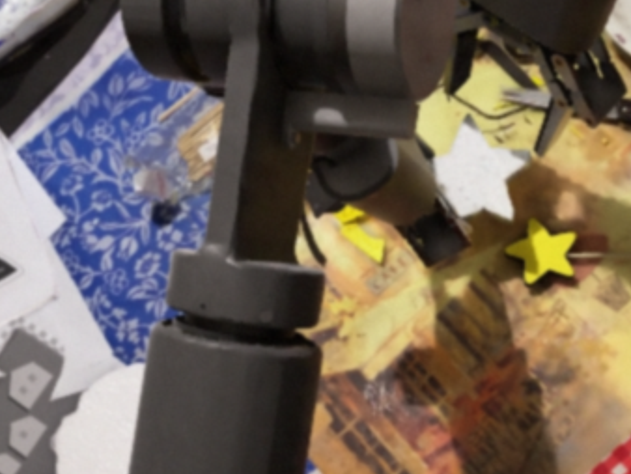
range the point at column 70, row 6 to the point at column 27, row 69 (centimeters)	6.9
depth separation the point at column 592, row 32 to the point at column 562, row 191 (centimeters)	20.3
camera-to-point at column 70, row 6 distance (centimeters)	78.4
